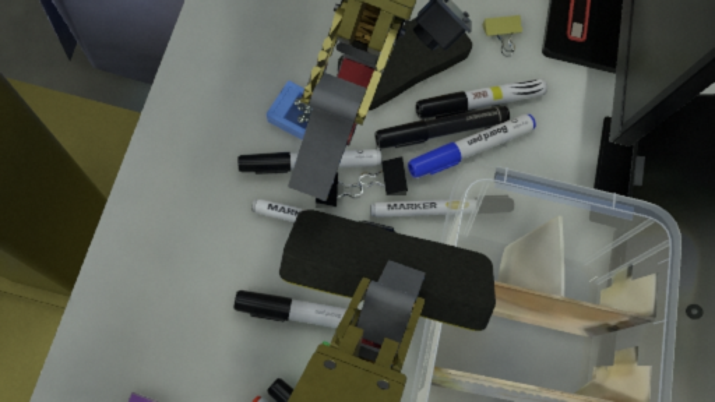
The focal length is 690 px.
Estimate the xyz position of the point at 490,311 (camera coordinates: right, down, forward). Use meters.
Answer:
(0.078, 0.065, 0.402)

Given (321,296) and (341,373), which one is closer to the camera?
(341,373)

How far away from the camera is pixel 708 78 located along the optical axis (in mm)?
468

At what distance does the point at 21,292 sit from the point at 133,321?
52.9 cm

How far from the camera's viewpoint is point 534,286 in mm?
558

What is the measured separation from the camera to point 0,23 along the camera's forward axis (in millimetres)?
1504

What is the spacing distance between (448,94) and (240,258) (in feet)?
0.830

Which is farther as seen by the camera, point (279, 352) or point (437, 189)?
point (437, 189)

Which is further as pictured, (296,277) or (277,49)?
(277,49)

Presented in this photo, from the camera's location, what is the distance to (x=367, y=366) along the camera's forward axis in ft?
0.929

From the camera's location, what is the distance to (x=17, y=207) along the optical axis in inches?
28.79

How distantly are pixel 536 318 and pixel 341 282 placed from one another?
253 millimetres

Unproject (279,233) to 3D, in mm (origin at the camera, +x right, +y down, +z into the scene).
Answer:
(-71, 30, 627)

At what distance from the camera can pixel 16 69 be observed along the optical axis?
147.0 cm

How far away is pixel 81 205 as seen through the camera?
2.931 feet

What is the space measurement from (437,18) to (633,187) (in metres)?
0.345

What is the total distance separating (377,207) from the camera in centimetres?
62.7
